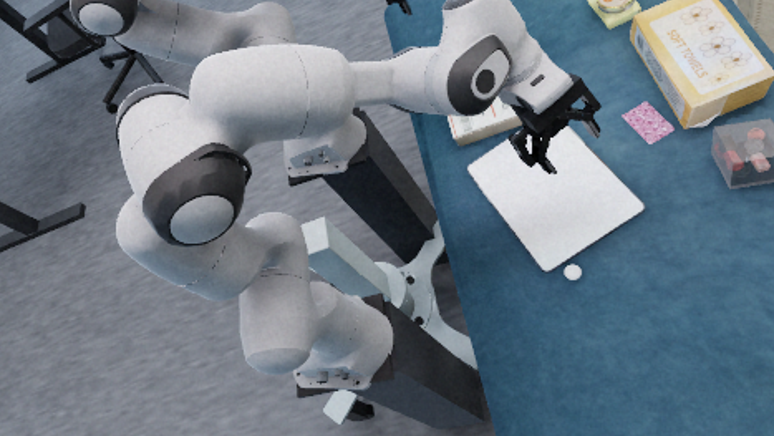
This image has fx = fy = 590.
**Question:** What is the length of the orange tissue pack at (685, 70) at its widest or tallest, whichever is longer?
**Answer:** about 25.3 cm

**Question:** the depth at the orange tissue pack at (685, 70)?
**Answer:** about 109.5 cm

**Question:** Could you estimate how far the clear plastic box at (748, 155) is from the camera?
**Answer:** about 96.5 cm

